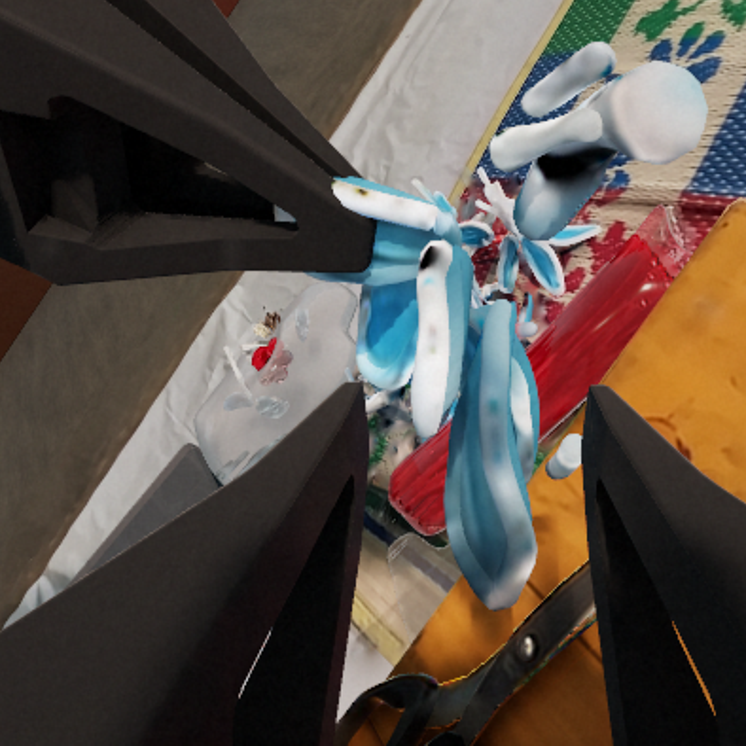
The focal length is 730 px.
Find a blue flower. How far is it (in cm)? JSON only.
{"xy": [423, 339], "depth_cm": 11.3}
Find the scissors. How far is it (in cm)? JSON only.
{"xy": [500, 684], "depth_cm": 21.5}
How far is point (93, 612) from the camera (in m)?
0.057
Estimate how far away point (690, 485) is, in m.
0.078
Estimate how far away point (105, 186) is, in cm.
15.8
